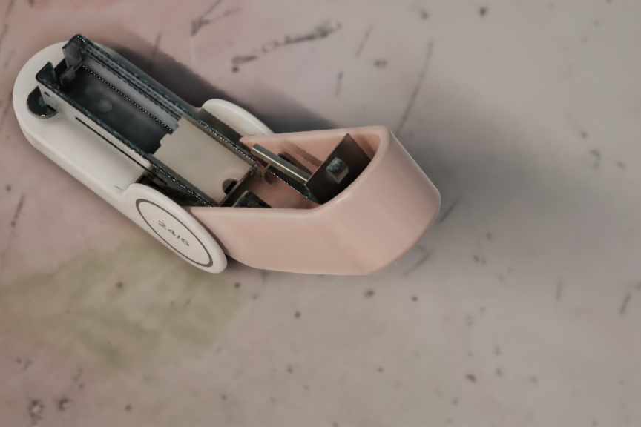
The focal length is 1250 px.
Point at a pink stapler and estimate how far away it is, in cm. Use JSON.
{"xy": [176, 160], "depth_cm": 25.6}
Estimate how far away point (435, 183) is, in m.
0.28
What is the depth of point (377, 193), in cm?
20.3
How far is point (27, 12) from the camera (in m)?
0.29
